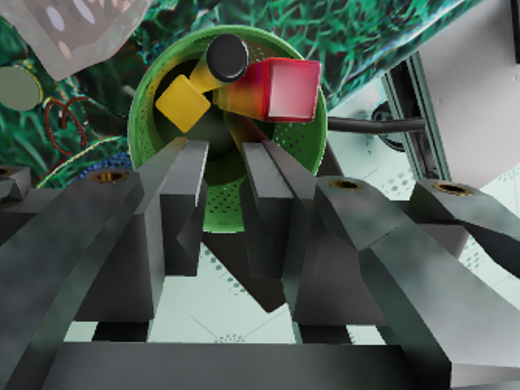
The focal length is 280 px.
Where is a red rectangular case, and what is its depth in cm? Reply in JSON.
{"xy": [252, 95], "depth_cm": 10.2}
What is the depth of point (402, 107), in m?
0.70
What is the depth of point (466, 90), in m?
0.61
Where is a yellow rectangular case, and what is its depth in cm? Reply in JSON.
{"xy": [188, 101], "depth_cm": 12.9}
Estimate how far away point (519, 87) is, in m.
0.63
